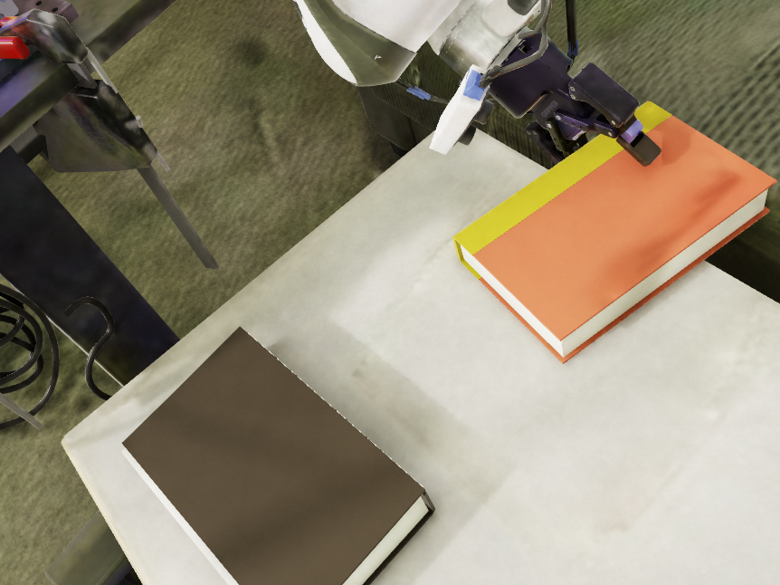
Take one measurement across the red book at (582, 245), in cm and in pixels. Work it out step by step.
Real span ≈ 24.7 cm
Opposite edges: (503, 304), (719, 144)
Span in pixels = sqrt((719 - 503)^2 + (304 - 144)^2) = 269 px
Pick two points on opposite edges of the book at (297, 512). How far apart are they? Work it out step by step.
Real span ≈ 24.3 cm
Opposite edges: (175, 389), (369, 584)
Span in pixels = sqrt((369 - 175)^2 + (584 - 389)^2) = 275 px
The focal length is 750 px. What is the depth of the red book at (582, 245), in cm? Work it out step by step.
Distance = focal length * real span / span in pixels = 750 * 24.7 / 269 = 68.9 cm
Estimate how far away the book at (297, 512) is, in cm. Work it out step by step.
Distance = focal length * real span / span in pixels = 750 * 24.3 / 275 = 66.3 cm
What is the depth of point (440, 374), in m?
0.680
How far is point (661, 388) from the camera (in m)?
0.618
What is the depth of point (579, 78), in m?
0.658
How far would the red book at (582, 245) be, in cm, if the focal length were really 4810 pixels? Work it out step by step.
Distance = focal length * real span / span in pixels = 4810 * 24.7 / 269 = 441.7 cm
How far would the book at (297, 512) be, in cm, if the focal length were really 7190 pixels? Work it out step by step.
Distance = focal length * real span / span in pixels = 7190 * 24.3 / 275 = 635.3 cm
